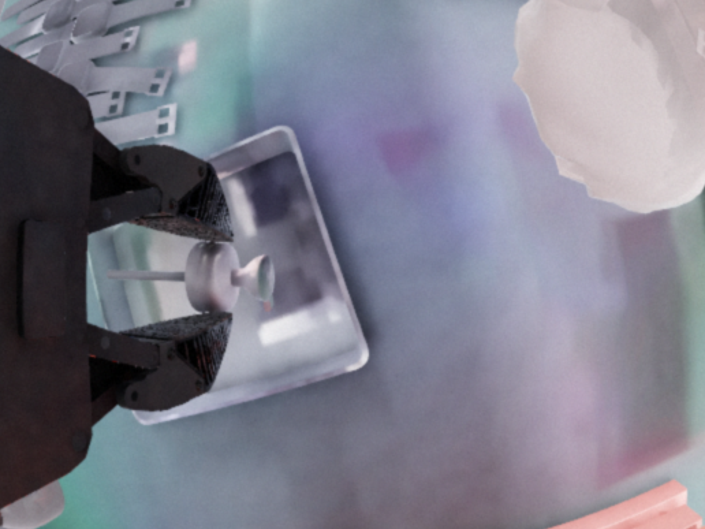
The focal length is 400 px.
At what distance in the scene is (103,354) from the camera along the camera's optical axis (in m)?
0.093

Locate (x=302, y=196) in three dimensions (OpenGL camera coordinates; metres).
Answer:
(-0.030, 0.041, -0.240)

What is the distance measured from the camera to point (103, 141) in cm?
9.6

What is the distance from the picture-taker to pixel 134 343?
10.7 centimetres

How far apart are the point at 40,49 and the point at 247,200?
0.960ft

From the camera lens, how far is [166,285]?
24.8cm

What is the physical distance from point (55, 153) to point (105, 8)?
1.073ft

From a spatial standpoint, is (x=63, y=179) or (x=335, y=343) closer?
(x=63, y=179)

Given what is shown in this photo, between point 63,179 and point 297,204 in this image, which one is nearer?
point 63,179

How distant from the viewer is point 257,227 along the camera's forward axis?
24.2 centimetres

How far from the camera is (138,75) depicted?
0.256 metres

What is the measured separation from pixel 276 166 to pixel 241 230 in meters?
0.046

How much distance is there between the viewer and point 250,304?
0.241 meters

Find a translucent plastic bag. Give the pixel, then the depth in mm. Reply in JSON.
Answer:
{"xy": [670, 75], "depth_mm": 123}

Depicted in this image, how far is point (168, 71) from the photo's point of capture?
0.253 metres

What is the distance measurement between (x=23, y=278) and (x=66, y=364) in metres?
0.021

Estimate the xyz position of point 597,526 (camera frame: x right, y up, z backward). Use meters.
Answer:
(0.163, -0.180, -0.196)

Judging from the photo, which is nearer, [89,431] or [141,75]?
[89,431]
